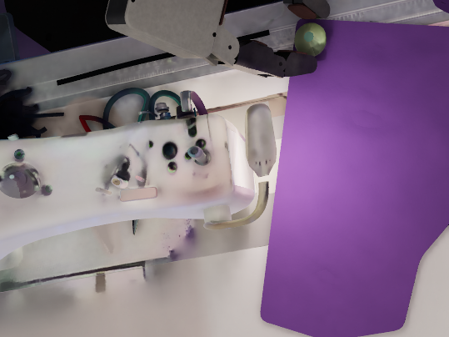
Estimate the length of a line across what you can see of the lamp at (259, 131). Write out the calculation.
Actual size ≈ 8.1 cm
Edge pixels: (258, 103), (262, 176)
Size in the image = √((262 − 258)² + (176 − 103)²) = 73 px
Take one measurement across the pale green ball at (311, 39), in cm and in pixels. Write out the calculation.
Actual size ≈ 3.8 cm
Edge pixels: (295, 33), (325, 44)
Size in the image = √((325 − 295)² + (44 − 33)²) = 32 px
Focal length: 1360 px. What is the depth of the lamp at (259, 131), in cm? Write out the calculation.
Depth = focal length × actual size ÷ size in the image = 1360 × 8.1 ÷ 73 = 150.9 cm
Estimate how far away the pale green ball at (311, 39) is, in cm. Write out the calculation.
Depth = focal length × actual size ÷ size in the image = 1360 × 3.8 ÷ 32 = 161.5 cm
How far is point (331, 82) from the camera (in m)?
1.637
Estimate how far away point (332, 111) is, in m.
1.630
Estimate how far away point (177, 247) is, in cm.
167.6
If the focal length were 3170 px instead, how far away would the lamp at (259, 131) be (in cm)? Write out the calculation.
Depth = focal length × actual size ÷ size in the image = 3170 × 8.1 ÷ 73 = 351.7 cm
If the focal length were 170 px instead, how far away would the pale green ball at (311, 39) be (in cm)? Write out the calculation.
Depth = focal length × actual size ÷ size in the image = 170 × 3.8 ÷ 32 = 20.2 cm
